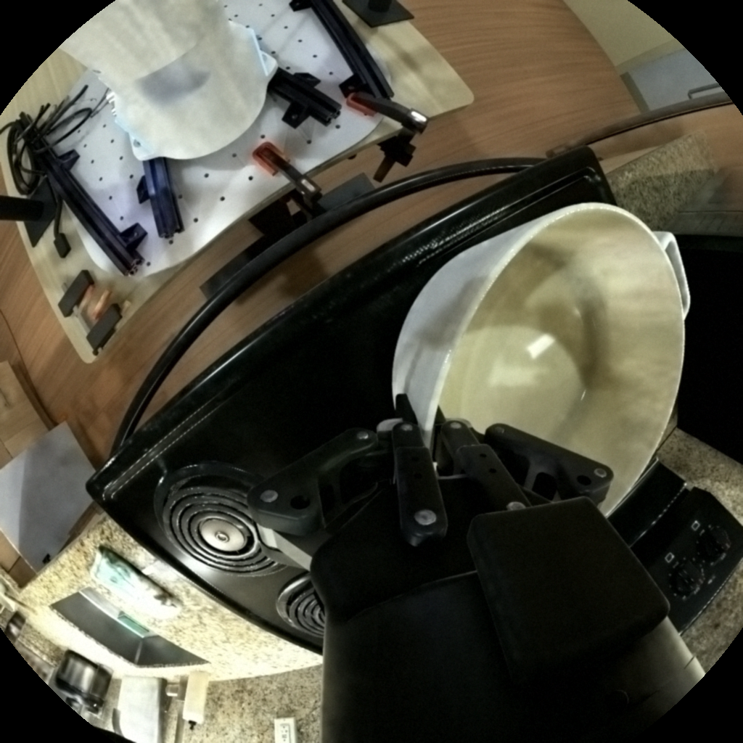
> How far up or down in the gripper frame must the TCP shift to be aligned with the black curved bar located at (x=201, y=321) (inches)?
1.3 up
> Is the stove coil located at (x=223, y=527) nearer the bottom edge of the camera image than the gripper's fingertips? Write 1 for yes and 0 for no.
1
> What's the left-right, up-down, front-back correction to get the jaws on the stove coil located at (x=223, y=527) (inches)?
7.3 to the left / 7.0 down / 2.6 forward
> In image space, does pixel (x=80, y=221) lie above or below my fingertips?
above
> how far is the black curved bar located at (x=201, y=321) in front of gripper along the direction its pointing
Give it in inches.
5.8
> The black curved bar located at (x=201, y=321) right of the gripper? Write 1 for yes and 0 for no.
0
